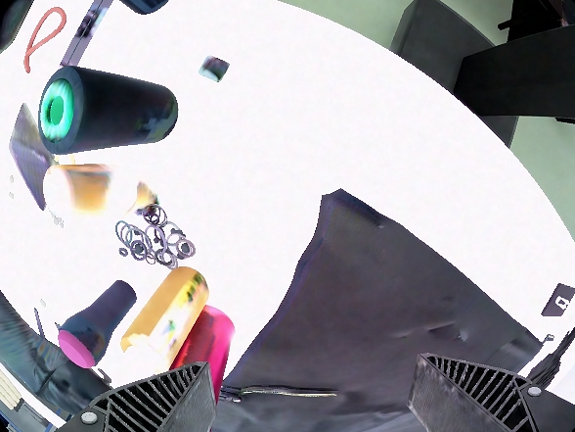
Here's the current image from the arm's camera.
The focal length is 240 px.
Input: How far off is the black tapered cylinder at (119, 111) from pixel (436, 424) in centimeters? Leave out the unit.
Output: 20.9
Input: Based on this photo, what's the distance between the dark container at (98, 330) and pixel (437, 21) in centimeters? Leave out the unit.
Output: 105.4
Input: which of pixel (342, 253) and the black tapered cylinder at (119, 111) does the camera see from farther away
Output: pixel (342, 253)
